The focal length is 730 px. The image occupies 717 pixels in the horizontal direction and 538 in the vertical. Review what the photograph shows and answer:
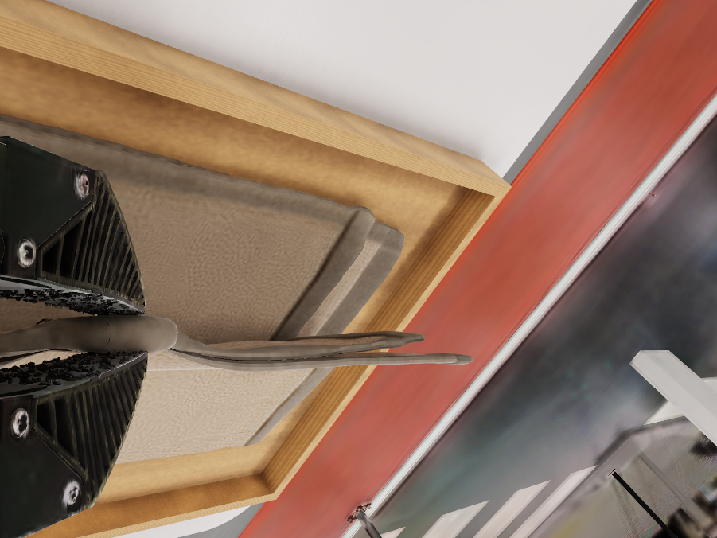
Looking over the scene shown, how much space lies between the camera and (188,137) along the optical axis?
10.58 inches

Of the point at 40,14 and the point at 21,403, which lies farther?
the point at 40,14

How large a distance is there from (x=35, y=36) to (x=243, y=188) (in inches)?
4.33

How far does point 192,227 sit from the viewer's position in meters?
0.290

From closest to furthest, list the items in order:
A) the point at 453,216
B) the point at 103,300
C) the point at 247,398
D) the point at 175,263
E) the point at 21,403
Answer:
the point at 21,403 < the point at 103,300 < the point at 175,263 < the point at 247,398 < the point at 453,216

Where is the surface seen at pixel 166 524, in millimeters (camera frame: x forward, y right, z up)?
(424, -111, -147)

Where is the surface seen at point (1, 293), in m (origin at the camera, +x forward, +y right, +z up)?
(0.158, -0.077, -0.005)

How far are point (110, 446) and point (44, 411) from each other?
31 millimetres

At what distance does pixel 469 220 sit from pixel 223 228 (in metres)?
0.156

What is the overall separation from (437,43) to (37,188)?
0.229 meters

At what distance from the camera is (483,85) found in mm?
366

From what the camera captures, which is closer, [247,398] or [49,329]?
[49,329]

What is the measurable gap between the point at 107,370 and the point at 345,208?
7.44 inches

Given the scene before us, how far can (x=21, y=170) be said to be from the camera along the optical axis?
5.13 inches

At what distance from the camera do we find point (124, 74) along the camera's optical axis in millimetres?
217

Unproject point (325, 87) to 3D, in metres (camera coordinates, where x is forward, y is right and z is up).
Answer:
(0.304, -0.014, 0.075)

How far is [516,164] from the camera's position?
6.778 ft

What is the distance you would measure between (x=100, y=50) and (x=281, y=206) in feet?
0.385

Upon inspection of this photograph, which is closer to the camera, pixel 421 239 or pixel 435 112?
pixel 435 112

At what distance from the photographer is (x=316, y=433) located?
1.520ft

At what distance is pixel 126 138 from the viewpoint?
0.253 m

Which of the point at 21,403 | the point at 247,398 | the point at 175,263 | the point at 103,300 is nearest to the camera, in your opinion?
the point at 21,403

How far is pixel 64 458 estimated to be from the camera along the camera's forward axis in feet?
0.474
